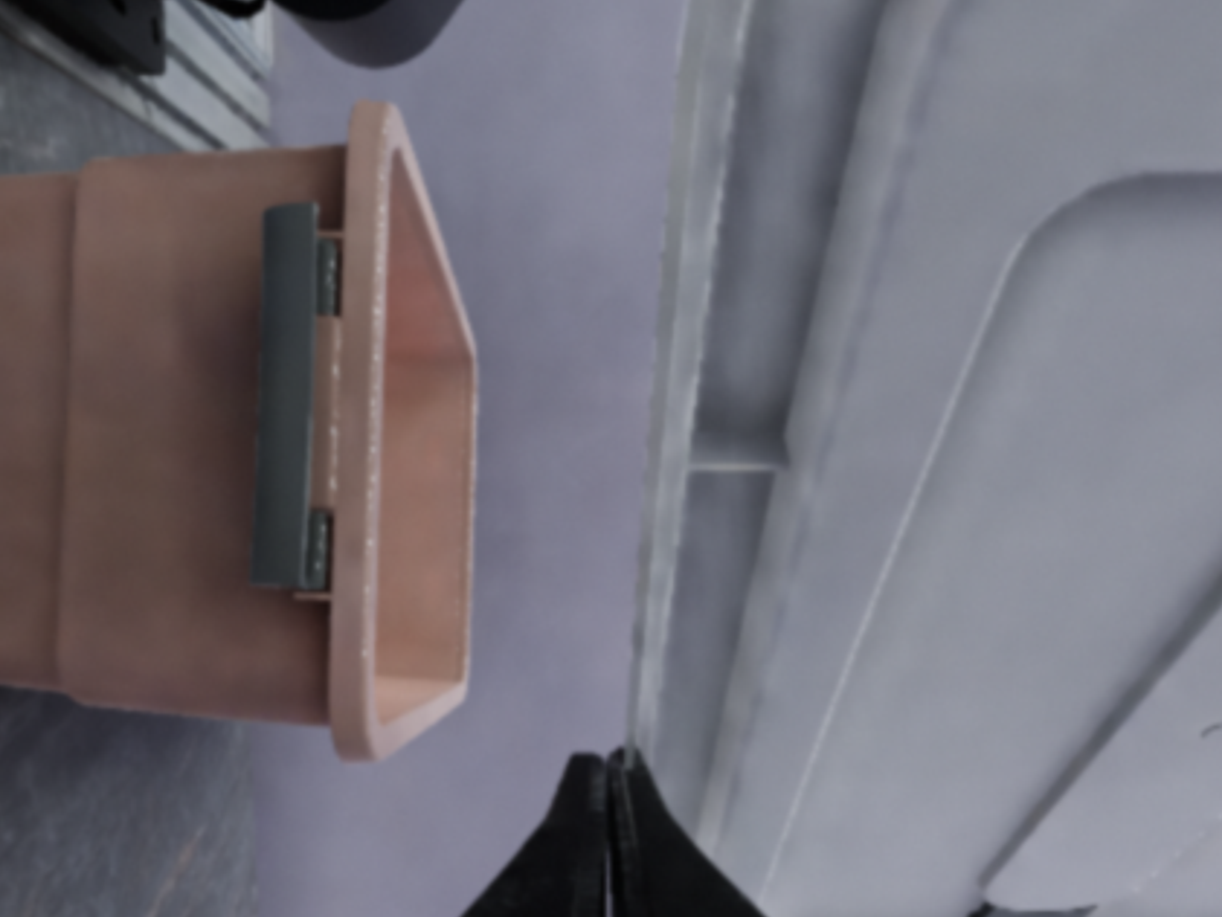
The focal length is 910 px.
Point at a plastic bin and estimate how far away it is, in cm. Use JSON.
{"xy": [303, 428], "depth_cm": 24.6}
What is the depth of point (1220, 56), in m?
0.074
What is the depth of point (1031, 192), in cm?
8.3
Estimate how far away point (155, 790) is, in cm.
46.1
